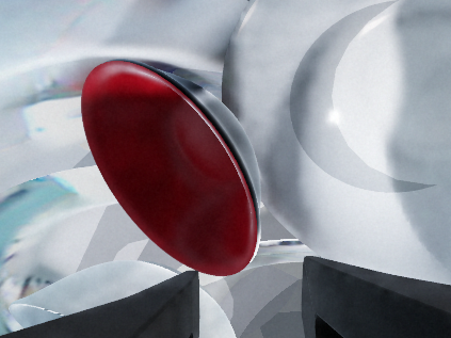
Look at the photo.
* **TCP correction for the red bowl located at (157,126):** Left by 3.8 cm, up by 2.2 cm.
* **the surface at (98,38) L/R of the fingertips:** Left.
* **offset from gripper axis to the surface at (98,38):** Left by 4.9 cm, up by 5.8 cm.
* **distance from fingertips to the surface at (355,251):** 9.8 cm.
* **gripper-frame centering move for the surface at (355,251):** Right by 4.9 cm, down by 2.8 cm.
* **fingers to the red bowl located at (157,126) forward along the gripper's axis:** 10.1 cm.
